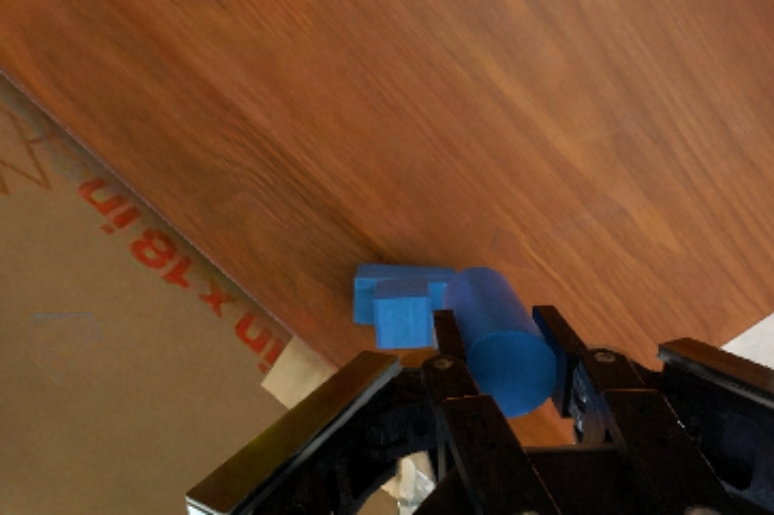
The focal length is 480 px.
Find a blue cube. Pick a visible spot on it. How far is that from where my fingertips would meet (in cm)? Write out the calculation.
Where the fingertips would meet: at (491, 332), depth ~ 17.1 cm
Blue cube: at (413, 319), depth ~ 25.0 cm
Forward = object depth - fingertip depth = 25.0 - 17.1 = 7.9 cm
Right of the fingertips ~ -2.3 cm
Down from the fingertips ~ 0.0 cm
Distance = sqrt(forward**2 + right**2 + down**2) = sqrt(7.9**2 + (-2.3)**2 + 0.0**2) = 8.2 cm
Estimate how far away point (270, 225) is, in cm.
29.6
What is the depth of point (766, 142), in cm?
26.6
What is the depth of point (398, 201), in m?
0.287
